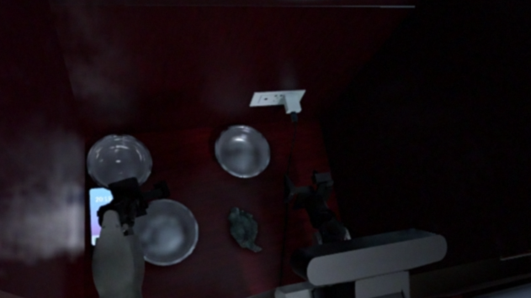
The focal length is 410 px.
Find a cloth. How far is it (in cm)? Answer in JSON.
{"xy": [242, 222], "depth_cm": 123.3}
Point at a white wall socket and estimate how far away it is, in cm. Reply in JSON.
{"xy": [264, 98], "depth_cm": 120.2}
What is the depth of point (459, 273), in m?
2.26
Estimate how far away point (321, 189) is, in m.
1.07
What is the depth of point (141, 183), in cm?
116.4
